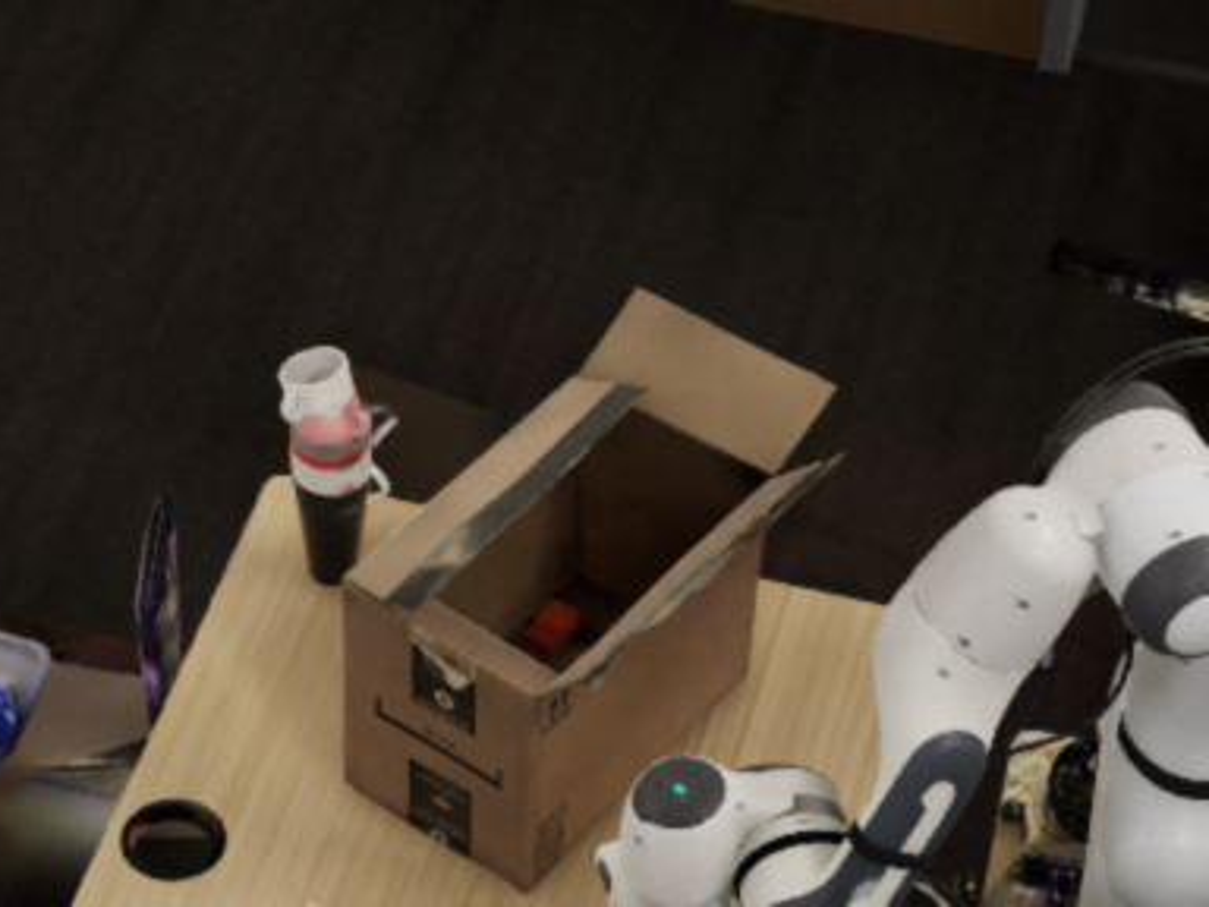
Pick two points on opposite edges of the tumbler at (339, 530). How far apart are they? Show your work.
Real size ≈ 5.8 cm
Endpoints: (302, 532), (364, 530)
Size in pixels = √((364 − 302)² + (532 − 530)²) = 62 px
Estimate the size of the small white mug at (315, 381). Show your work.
Real size ≈ 6.0 cm
Endpoints: (283, 389), (348, 375)
Size in pixels = √((348 − 283)² + (389 − 375)²) = 66 px
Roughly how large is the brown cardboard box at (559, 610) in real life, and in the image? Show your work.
Real size ≈ 53.7 cm
Endpoints: (371, 799), (802, 368)
Size in pixels = √((802 − 371)² + (799 − 368)²) = 610 px
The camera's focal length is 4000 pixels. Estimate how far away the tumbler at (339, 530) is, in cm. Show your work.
Distance = focal length × real size / size in pixels = 4000 × 5.8 / 62 = 374.2 cm
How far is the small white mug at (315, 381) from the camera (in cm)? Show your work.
Distance = focal length × real size / size in pixels = 4000 × 6.0 / 66 = 363.6 cm
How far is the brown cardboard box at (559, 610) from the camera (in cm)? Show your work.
Distance = focal length × real size / size in pixels = 4000 × 53.7 / 610 = 352.1 cm
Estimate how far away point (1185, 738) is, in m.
3.00
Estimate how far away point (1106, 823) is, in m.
3.06
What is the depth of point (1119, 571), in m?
2.82
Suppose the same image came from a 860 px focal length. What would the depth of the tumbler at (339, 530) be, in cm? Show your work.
Distance = focal length × real size / size in pixels = 860 × 5.8 / 62 = 80.5 cm
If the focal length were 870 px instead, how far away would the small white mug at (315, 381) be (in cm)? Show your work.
Distance = focal length × real size / size in pixels = 870 × 6.0 / 66 = 79.1 cm
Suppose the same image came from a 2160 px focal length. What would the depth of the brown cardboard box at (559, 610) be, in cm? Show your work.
Distance = focal length × real size / size in pixels = 2160 × 53.7 / 610 = 190.2 cm
